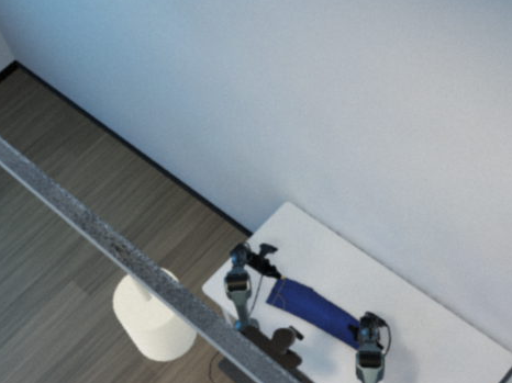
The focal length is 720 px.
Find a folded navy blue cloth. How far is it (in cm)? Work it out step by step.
Pixel: (295, 292)
Edge pixels: (313, 324), (326, 299)
Apparent size = √((326 − 313)² + (324 − 299)²) = 28 px
Actual size ≈ 12.6 cm
Distance from the camera = focal length × actual size / apparent size = 720 × 12.6 / 28 = 324.0 cm
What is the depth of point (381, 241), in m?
2.998
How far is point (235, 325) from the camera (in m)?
2.870
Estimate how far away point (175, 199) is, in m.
4.405
